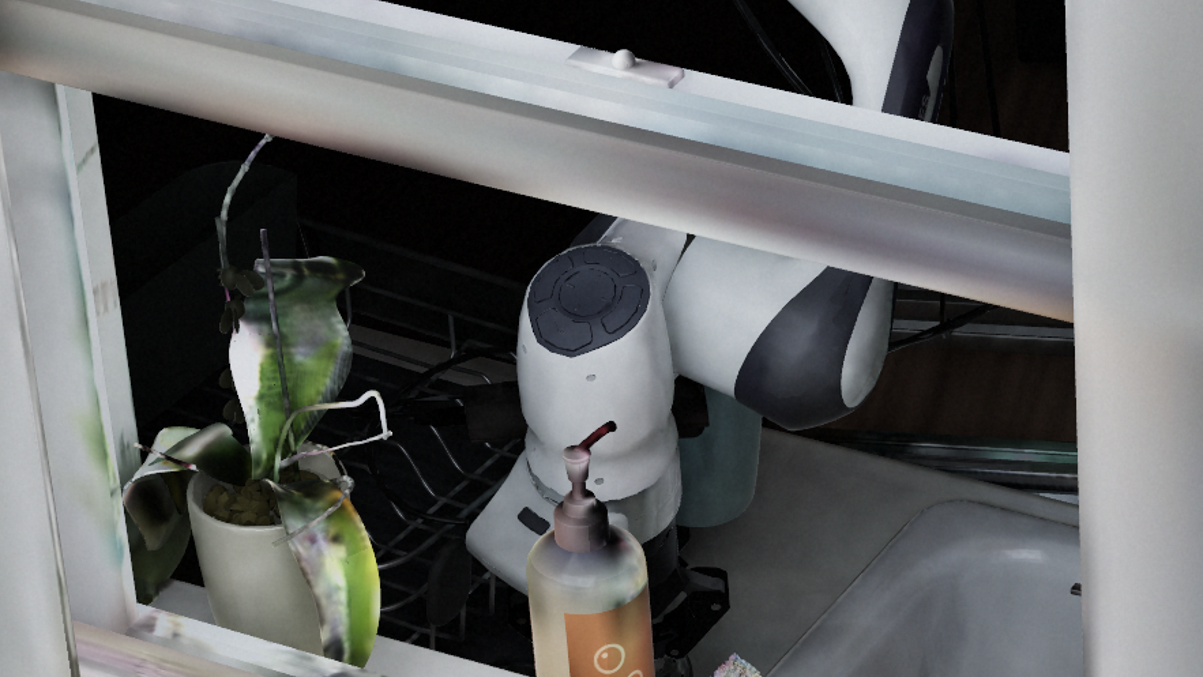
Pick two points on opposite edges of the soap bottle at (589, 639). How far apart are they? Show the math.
True span ≈ 6.1 cm
Edge pixels: (532, 644), (652, 635)
Span in pixels = √((652 − 532)² + (644 − 635)²) = 120 px
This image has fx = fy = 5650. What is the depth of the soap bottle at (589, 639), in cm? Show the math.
Distance from the camera = focal length × true span / span in pixels = 5650 × 6.1 / 120 = 287.2 cm
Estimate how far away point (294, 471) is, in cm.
297.7
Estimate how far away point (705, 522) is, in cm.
351.9
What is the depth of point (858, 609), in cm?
345.0
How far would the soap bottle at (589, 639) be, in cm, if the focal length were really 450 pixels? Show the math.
Distance from the camera = focal length × true span / span in pixels = 450 × 6.1 / 120 = 22.9 cm
